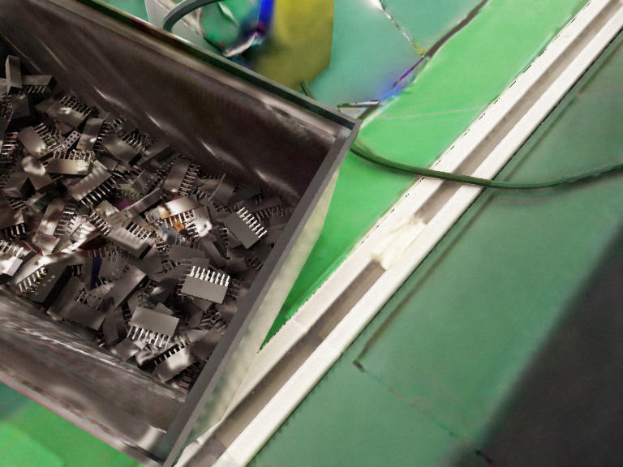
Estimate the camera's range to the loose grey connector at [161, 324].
175 mm.

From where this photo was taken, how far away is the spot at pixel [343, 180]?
278 mm.

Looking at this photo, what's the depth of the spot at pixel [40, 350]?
129 mm.

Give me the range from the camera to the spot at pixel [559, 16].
358 mm.

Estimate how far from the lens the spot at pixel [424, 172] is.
277 mm.

